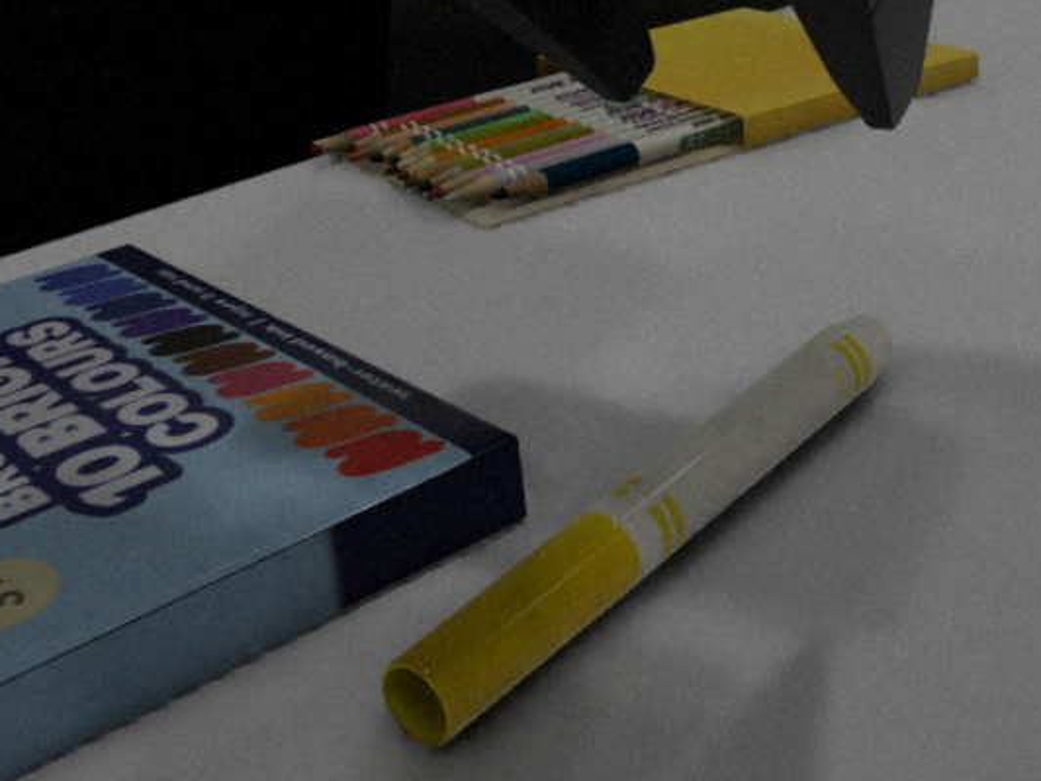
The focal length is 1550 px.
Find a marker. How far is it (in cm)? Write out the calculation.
Pixel: (740, 447)
Opposite edges: (722, 405), (772, 467)
Apparent span = sqrt((772 - 722)^2 + (467 - 405)^2) = 80 px
Physical span ≈ 1.4 cm
Depth = focal length * physical span / apparent span = 1550 * 1.4 / 80 = 27.1 cm
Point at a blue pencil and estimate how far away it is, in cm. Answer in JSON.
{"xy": [699, 136], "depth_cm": 46.5}
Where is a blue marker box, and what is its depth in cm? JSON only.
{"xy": [49, 500], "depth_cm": 26.5}
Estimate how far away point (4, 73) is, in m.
0.86
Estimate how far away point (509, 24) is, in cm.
23.4
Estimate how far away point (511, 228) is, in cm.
42.3
